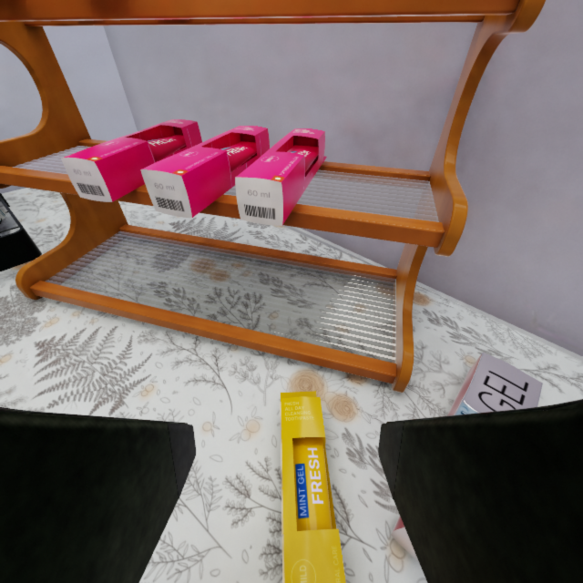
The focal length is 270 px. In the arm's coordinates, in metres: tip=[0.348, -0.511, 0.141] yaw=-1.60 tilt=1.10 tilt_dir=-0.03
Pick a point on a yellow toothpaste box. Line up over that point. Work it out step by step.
Yellow toothpaste box: pixel (319, 553)
Spot straight below the gripper: (286, 511)
Gap right in the picture ≈ 0.020 m
Gap up in the picture ≈ -0.019 m
Picture right, in the arm's axes = (cos(yaw), sin(yaw)) = (cos(-1.60), sin(-1.60)) = (-0.029, -1.000)
Picture up, in the arm's axes = (-sin(yaw), cos(yaw)) = (1.000, -0.029)
Move = gap right × picture right + gap up × picture up = 0.020 × (-0.029, -1.000) + (-0.019) × (1.000, -0.029) = (-0.020, -0.019) m
Goal = tip + move = (0.348, -0.511) + (-0.020, -0.019) = (0.328, -0.530) m
Distance to move = √((-0.020)² + (-0.019)²) = 0.028 m
Lined up to begin with (within 0.02 m)? 0.028 ≥ 0.02, so no
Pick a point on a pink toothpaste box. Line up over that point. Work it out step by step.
Pink toothpaste box: pixel (263, 202)
Spot straight below the gripper: (286, 511)
Gap right in the picture ≈ -0.018 m
Gap up in the picture ≈ 0.156 m
Picture right, in the arm's axes = (cos(yaw), sin(yaw)) = (cos(-1.60), sin(-1.60)) = (-0.029, -1.000)
Picture up, in the arm's axes = (-sin(yaw), cos(yaw)) = (1.000, -0.029)
Move = gap right × picture right + gap up × picture up = -0.018 × (-0.029, -1.000) + 0.156 × (1.000, -0.029) = (0.157, 0.013) m
Goal = tip + move = (0.348, -0.511) + (0.157, 0.013) = (0.505, -0.498) m
Distance to move = √(0.157² + 0.013²) = 0.158 m
Lined up to begin with (within 0.02 m)? 0.158 ≥ 0.02, so no
